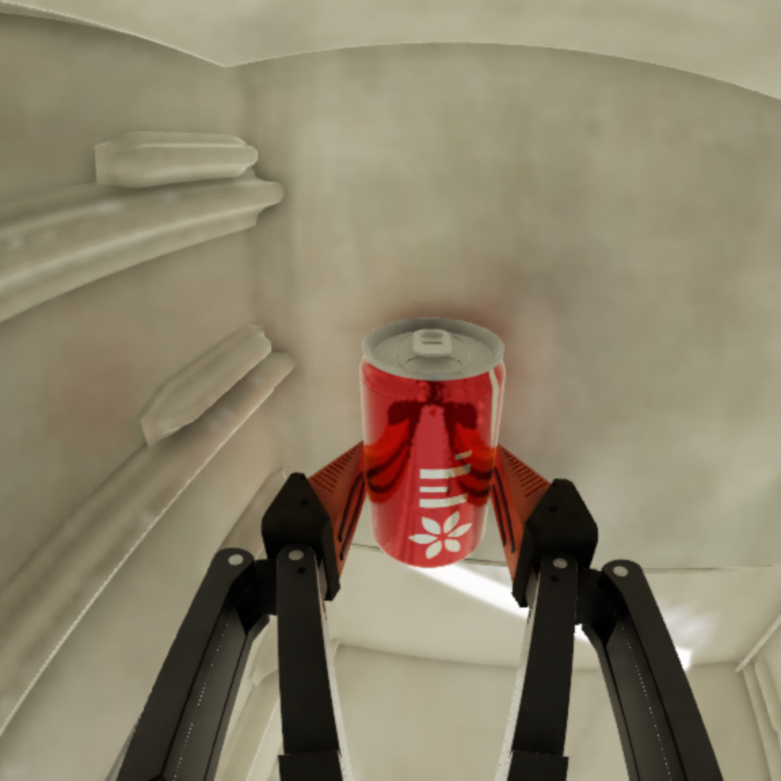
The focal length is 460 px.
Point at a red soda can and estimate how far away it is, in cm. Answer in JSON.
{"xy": [408, 407], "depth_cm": 15.2}
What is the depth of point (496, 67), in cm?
15.8
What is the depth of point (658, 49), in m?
0.093
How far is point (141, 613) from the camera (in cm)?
13.0
